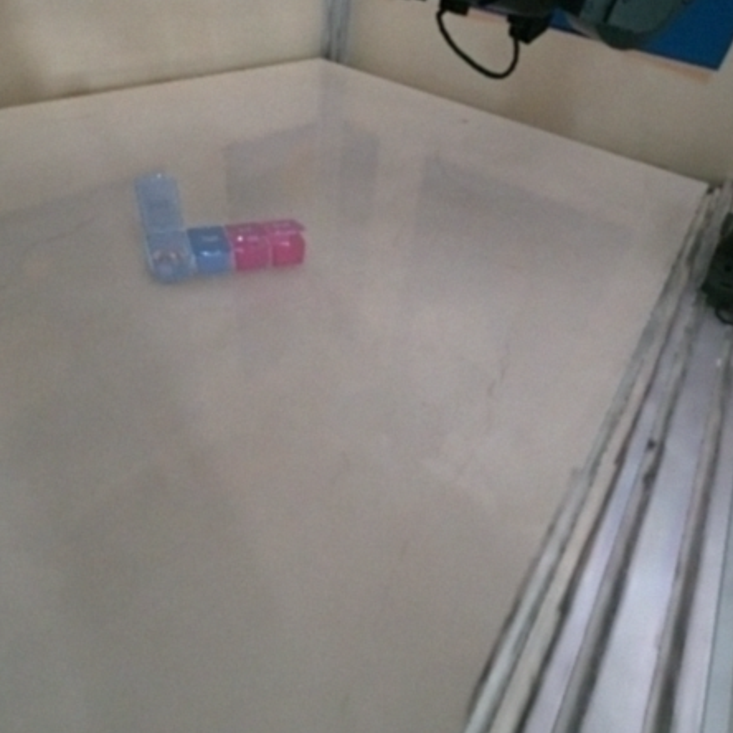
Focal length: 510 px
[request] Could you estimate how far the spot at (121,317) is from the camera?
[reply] approx. 347 millimetres
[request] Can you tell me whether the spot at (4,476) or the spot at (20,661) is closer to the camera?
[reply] the spot at (20,661)
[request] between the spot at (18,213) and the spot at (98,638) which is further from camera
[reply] the spot at (18,213)
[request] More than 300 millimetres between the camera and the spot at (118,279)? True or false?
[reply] true
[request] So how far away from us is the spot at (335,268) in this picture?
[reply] approx. 421 millimetres
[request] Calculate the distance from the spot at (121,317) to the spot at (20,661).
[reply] approx. 208 millimetres
